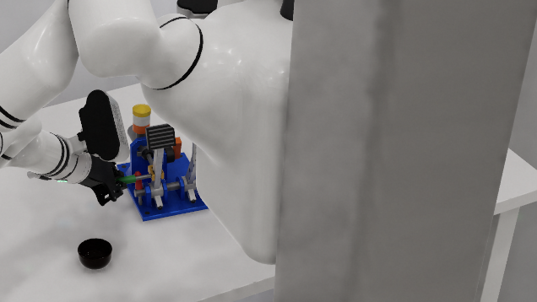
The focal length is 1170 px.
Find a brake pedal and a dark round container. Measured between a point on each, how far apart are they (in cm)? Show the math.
Brake pedal: at (154, 142), depth ~ 170.4 cm
Dark round container: at (94, 254), depth ~ 172.8 cm
Gap in the image plane ~ 18.6 cm
Depth gap = 172.8 - 170.4 = 2.4 cm
Distance = sqrt(gap in the image plane**2 + depth gap**2) = sqrt(18.6**2 + 2.4**2) = 18.8 cm
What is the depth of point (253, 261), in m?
1.715
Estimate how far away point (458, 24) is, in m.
0.996
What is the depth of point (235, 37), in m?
1.220
